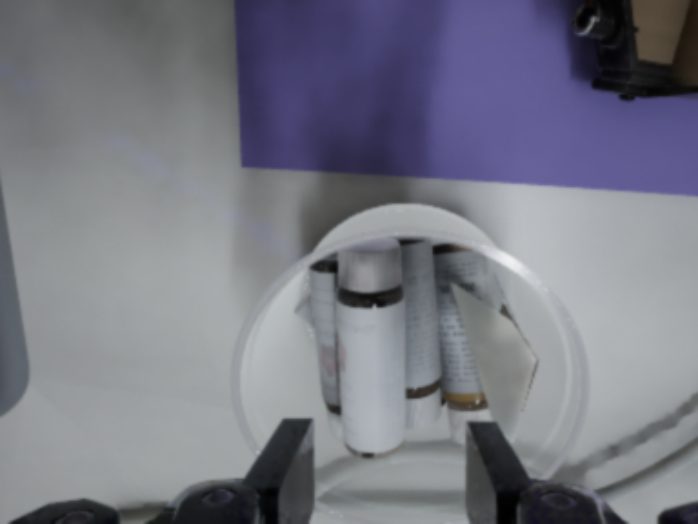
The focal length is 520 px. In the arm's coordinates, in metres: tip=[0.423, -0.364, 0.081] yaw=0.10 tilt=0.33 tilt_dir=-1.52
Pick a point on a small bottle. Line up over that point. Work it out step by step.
Small bottle: at (375, 379)
Where the gripper would land: (392, 343)
Gap right in the picture ≈ -0.006 m
Gap up in the picture ≈ -0.012 m
Picture right, in the arm's axes = (cos(yaw), sin(yaw)) = (cos(0.10), sin(0.10)) = (0.995, 0.100)
Picture up, in the arm's axes = (-sin(yaw), cos(yaw)) = (-0.100, 0.995)
Move = gap right × picture right + gap up × picture up = -0.006 × (0.995, 0.100) + (-0.012) × (-0.100, 0.995) = (-0.005, -0.013) m
Target = tip + move = (0.423, -0.364) + (-0.005, -0.013) = (0.418, -0.377) m
Length of the move = √((-0.005)² + (-0.013)²) = 0.014 m
Lined up before moving (within 0.02 m)? 0.014 < 0.02, so yes
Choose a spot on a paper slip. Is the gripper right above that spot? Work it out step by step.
Paper slip: at (506, 346)
Where the gripper would land: (392, 343)
Gap right in the picture ≈ 0.041 m
Gap up in the picture ≈ -0.009 m
Picture right, in the arm's axes = (cos(yaw), sin(yaw)) = (cos(0.10), sin(0.10)) = (0.995, 0.100)
Picture up, in the arm's axes = (-sin(yaw), cos(yaw)) = (-0.100, 0.995)
Move = gap right × picture right + gap up × picture up = 0.041 × (0.995, 0.100) + (-0.009) × (-0.100, 0.995) = (0.042, -0.005) m
Target = tip + move = (0.423, -0.364) + (0.042, -0.005) = (0.465, -0.369) m
Length of the move = √(0.042² + (-0.005)²) = 0.042 m
Lined up (within 0.02 m)? 0.042 ≥ 0.02, so no
